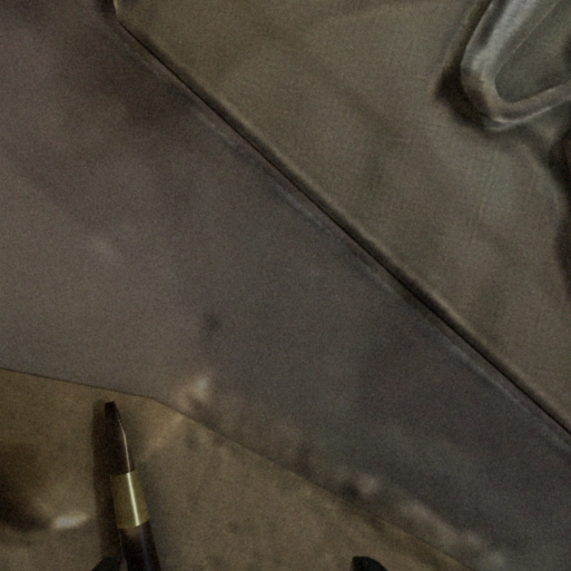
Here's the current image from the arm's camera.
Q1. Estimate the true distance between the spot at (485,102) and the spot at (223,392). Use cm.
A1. 11 cm

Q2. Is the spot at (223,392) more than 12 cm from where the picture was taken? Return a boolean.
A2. True

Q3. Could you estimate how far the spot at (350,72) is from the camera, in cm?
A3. 17 cm

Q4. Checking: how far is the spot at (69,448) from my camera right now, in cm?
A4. 16 cm

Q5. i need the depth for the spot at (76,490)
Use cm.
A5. 16 cm

